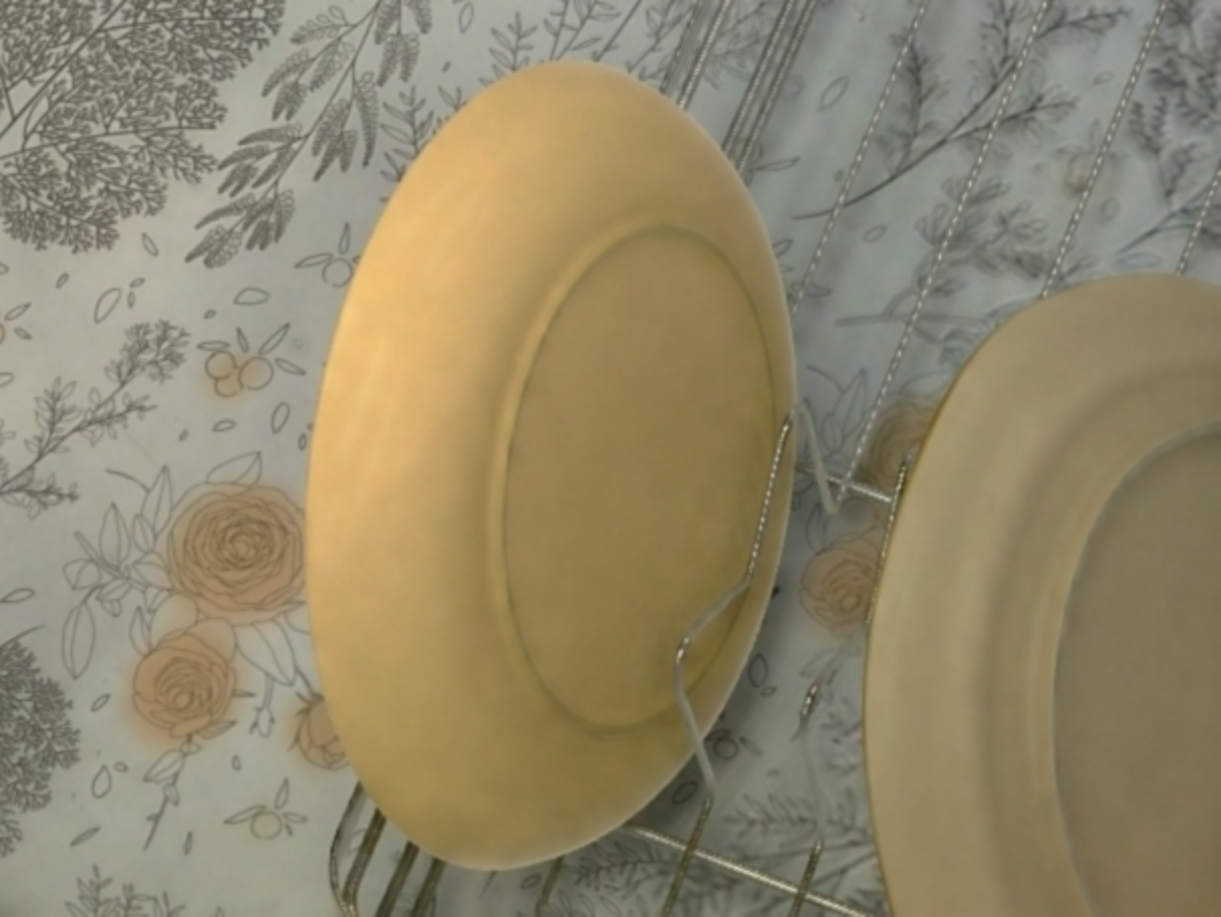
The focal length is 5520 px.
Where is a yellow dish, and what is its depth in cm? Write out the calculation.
Pixel: (472, 533)
Edges: (424, 850), (646, 84)
Size in the image = √((646 − 424)² + (850 − 84)²) = 798 px
True size ≈ 19.2 cm
Distance = focal length × true size ÷ size in the image = 5520 × 19.2 ÷ 798 = 132.8 cm
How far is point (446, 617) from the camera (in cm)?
127.8
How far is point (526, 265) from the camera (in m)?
1.287
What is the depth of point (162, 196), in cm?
150.0
